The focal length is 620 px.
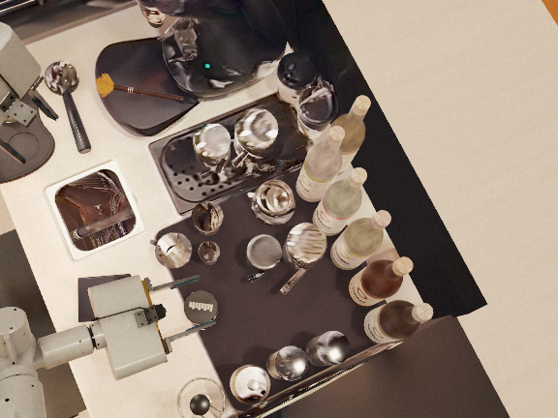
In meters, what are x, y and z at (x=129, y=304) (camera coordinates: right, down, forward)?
(-0.256, 0.163, 1.050)

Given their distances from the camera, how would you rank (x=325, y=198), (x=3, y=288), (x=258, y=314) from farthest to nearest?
(x=3, y=288) → (x=258, y=314) → (x=325, y=198)

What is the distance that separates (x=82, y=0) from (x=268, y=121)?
45.6 cm

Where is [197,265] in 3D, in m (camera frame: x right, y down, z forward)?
(-0.164, 0.114, 1.234)

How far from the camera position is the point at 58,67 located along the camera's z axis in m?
1.27

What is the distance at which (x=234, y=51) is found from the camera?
119.0 cm

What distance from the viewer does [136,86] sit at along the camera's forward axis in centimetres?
132.4

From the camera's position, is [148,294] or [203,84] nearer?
[148,294]

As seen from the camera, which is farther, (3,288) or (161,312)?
(3,288)

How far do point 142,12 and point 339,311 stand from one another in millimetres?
675

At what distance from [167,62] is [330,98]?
0.35 meters

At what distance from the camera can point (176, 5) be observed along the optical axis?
3.320 ft

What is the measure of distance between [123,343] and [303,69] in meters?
0.64

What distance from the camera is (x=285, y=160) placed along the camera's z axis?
1309 mm

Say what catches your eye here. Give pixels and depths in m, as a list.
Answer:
- square basin (97, 209): 1.402 m
- shiny metal container (307, 253): 1.153 m

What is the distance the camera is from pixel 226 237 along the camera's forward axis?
1254 mm

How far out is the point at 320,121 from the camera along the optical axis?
1.22 meters

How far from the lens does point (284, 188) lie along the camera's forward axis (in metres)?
1.24
